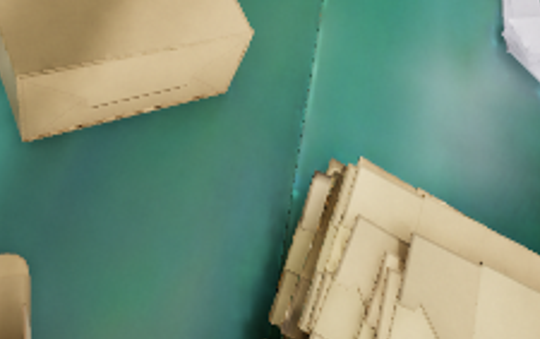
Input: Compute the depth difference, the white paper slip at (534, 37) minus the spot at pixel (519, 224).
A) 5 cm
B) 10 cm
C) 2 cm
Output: B
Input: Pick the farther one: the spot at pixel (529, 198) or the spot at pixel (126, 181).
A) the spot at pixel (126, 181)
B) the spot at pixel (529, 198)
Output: B
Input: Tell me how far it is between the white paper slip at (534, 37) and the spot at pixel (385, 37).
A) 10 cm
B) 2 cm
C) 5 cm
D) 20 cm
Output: D
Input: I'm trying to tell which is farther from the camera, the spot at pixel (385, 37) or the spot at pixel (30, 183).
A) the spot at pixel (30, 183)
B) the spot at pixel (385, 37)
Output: B
